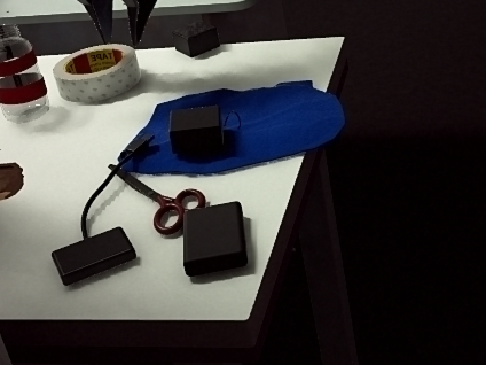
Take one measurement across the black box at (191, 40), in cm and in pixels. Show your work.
True size: about 6.8 cm
Edges: (175, 47), (217, 30)
Size in the image = sqrt((217 - 175)^2 + (47 - 30)^2) = 45 px
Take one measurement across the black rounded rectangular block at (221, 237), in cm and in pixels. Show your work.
True size: about 5.9 cm
Edges: (183, 244), (245, 233)
Size in the image = sqrt((245 - 183)^2 + (244 - 233)^2) = 63 px
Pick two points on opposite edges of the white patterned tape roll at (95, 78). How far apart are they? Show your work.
True size: about 11.3 cm
Edges: (56, 83), (138, 63)
Size in the image = sqrt((138 - 56)^2 + (83 - 63)^2) = 84 px
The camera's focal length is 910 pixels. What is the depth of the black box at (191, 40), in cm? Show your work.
Depth = focal length * true size / size in the image = 910 * 6.8 / 45 = 137.5 cm
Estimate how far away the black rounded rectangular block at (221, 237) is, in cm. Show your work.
Depth = focal length * true size / size in the image = 910 * 5.9 / 63 = 85.2 cm
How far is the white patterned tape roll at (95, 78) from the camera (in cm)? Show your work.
Depth = focal length * true size / size in the image = 910 * 11.3 / 84 = 122.4 cm
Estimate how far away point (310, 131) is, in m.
1.036
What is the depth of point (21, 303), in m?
0.843
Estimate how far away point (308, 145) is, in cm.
101.8
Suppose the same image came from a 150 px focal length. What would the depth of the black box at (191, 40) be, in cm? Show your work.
Depth = focal length * true size / size in the image = 150 * 6.8 / 45 = 22.7 cm
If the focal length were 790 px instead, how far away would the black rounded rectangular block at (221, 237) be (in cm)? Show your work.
Depth = focal length * true size / size in the image = 790 * 5.9 / 63 = 74.0 cm
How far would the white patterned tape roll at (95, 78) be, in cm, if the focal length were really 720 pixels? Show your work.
Depth = focal length * true size / size in the image = 720 * 11.3 / 84 = 96.9 cm
